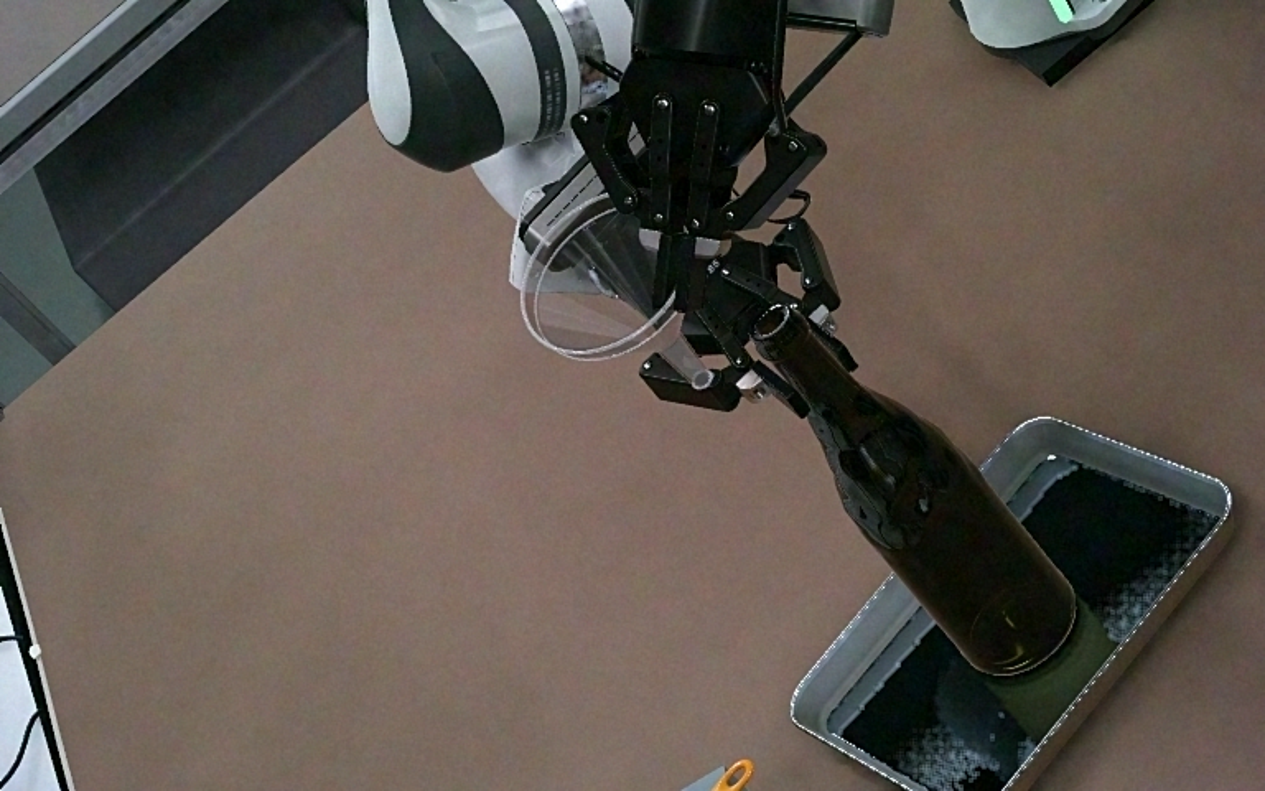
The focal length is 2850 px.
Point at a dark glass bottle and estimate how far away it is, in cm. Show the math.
Location: (987, 551)
Edge pixels: (855, 525), (953, 443)
Span in pixels = √((953 - 855)² + (525 - 443)²) = 128 px
Actual span ≈ 7.6 cm
Distance from the camera = focal length × actual span / span in pixels = 2850 × 7.6 / 128 = 169.2 cm
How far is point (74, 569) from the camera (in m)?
2.537
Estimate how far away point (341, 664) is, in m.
2.192
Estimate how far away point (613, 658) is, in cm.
200.0
